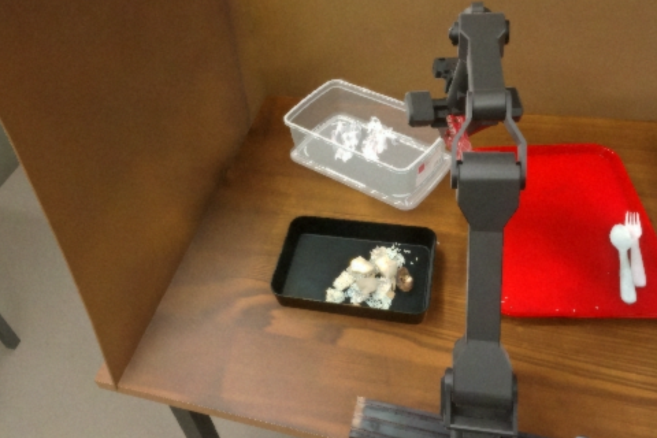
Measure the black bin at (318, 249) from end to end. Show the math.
Actual size: about 27.3 cm
Edge pixels: (278, 260), (432, 277)
Size in pixels = sqrt((432 - 278)^2 + (277 - 260)^2) = 155 px
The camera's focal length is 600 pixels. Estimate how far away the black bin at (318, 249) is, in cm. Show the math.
Depth = focal length * actual size / size in pixels = 600 * 27.3 / 155 = 105.7 cm
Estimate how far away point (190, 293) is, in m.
1.095
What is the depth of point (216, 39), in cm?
122.8
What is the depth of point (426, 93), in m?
0.995
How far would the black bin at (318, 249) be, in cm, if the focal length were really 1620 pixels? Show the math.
Depth = focal length * actual size / size in pixels = 1620 * 27.3 / 155 = 285.3 cm
